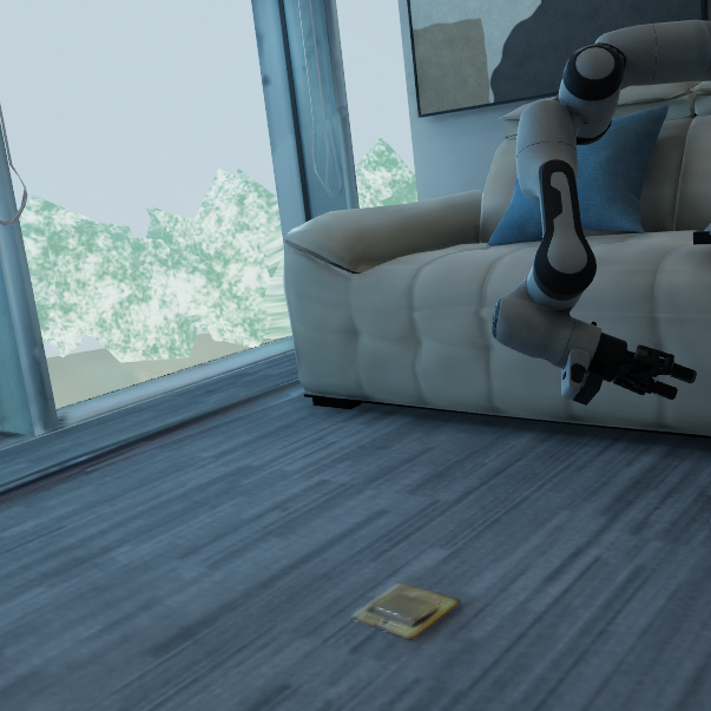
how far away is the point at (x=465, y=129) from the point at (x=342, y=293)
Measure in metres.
around 1.12 m
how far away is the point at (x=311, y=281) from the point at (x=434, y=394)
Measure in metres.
around 0.46 m
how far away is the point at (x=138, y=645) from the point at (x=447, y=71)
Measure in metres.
around 2.32 m
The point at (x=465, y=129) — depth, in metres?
around 2.97 m
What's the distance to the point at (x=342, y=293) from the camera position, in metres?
around 2.16 m
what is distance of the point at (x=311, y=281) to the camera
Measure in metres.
around 2.22 m
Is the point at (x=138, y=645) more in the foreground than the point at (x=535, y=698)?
no
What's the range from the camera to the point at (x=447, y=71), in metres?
around 2.93 m
